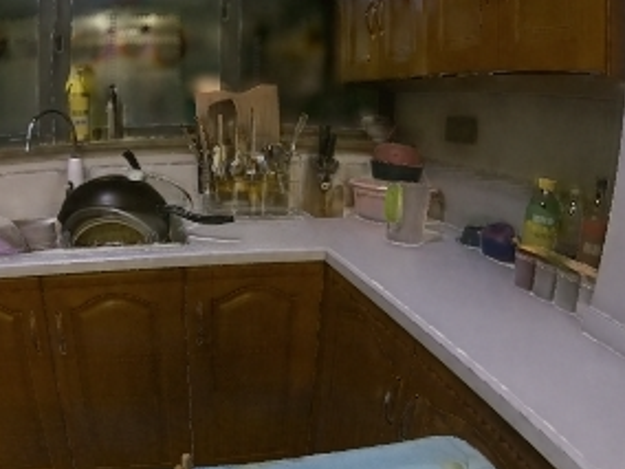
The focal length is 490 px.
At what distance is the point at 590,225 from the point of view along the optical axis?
1.005 meters

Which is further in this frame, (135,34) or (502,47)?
(135,34)

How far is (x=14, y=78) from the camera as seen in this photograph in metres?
1.528

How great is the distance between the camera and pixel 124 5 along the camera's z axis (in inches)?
63.33

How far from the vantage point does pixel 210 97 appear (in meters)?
1.544

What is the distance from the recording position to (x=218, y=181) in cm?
149.1

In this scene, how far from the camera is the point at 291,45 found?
1853 millimetres

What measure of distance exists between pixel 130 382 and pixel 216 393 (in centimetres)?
24.0

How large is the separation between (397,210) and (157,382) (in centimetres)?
79.1

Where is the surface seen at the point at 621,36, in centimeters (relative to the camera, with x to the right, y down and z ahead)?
(54.9, -36.3, 70.2)

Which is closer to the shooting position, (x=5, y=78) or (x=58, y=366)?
(x=58, y=366)

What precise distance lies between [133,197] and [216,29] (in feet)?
2.925

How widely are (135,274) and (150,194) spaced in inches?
9.48

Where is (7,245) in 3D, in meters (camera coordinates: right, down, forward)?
(-0.829, 0.008, 1.152)

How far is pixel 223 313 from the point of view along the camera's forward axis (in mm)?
1215

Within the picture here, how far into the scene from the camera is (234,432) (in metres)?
1.311
